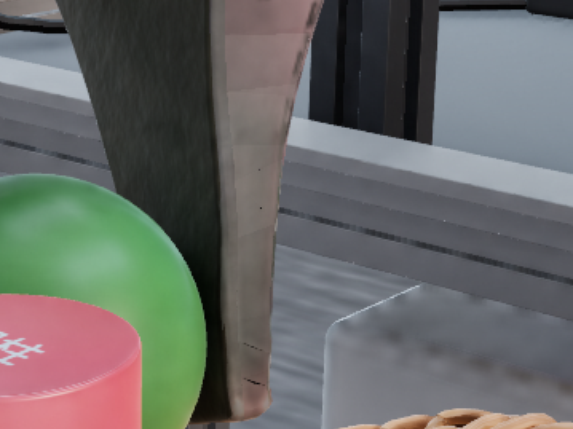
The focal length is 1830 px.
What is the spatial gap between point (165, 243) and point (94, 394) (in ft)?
0.215

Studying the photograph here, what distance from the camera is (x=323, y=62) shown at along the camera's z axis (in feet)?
1.951

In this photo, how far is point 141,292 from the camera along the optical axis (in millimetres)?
224

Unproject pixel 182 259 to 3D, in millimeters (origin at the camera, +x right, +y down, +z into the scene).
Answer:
(-13, 6, 238)

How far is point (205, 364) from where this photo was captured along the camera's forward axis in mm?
239

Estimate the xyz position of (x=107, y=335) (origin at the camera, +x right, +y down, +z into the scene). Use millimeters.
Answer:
(-18, 12, 181)

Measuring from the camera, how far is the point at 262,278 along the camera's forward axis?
0.797 feet

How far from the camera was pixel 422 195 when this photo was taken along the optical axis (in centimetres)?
53.5

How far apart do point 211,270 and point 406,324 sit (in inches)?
24.67

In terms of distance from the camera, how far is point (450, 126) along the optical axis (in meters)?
0.677

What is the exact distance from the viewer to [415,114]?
0.601 metres

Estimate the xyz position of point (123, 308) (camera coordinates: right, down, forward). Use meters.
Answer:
(-0.020, 0.011, 0.222)

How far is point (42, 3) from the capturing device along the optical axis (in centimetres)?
84.6

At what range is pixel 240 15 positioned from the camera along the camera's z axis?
9.39 inches
